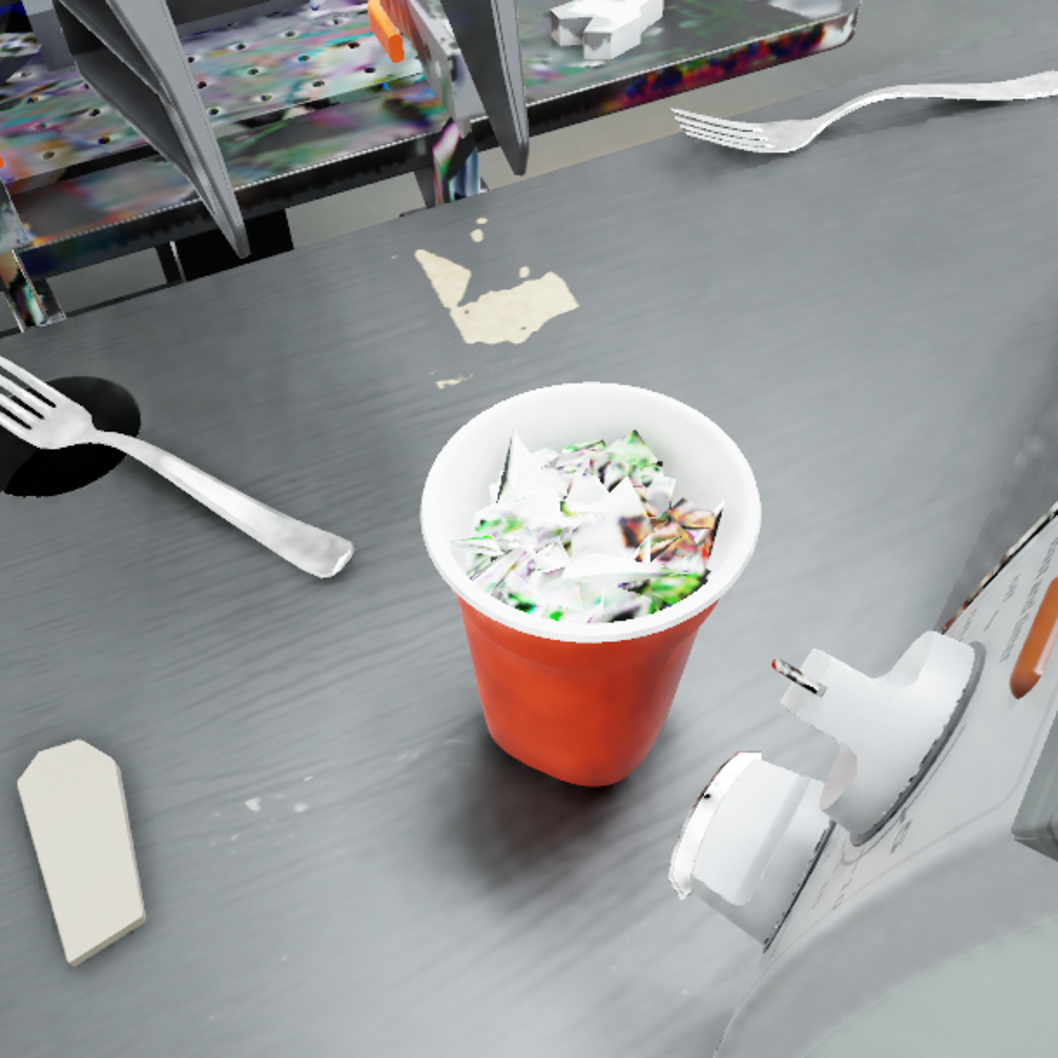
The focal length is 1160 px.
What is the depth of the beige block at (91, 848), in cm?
31.4
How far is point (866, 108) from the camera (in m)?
0.53
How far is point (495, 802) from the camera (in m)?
0.34
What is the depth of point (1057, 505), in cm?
19.0
